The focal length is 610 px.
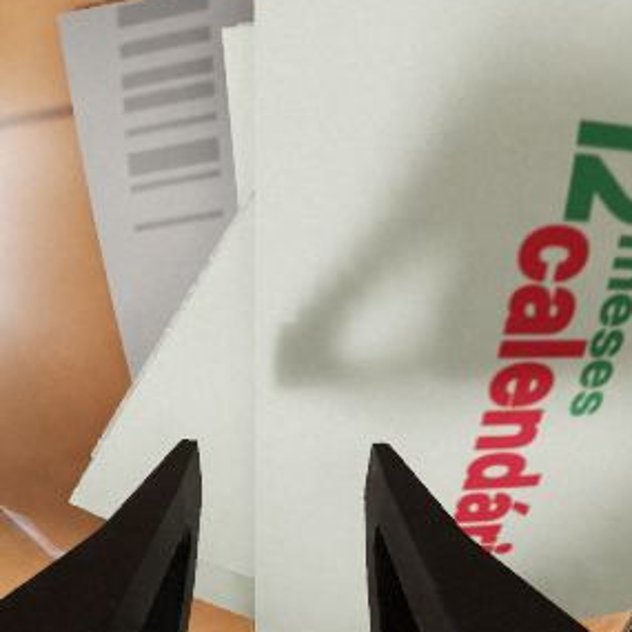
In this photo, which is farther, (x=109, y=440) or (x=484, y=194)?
(x=109, y=440)

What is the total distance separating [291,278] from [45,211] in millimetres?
81

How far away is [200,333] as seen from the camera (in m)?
0.123

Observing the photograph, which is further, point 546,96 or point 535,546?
point 535,546

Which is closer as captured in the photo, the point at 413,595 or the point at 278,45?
the point at 413,595

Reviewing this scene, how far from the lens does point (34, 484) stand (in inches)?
8.06

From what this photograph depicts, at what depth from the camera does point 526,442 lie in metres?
0.140

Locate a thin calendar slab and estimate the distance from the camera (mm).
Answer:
[595,225], 112 mm

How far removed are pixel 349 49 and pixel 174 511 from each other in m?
0.077

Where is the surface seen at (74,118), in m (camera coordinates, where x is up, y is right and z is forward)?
(0.050, -0.061, 0.141)

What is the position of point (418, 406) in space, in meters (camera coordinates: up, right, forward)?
(-0.020, 0.022, 0.132)

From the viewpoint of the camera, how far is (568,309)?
0.398 ft

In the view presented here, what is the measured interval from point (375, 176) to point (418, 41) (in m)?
0.025

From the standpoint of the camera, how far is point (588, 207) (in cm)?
11.0

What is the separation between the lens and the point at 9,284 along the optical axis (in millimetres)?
163

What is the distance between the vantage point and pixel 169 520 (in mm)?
80

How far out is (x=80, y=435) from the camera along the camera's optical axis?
0.633 feet
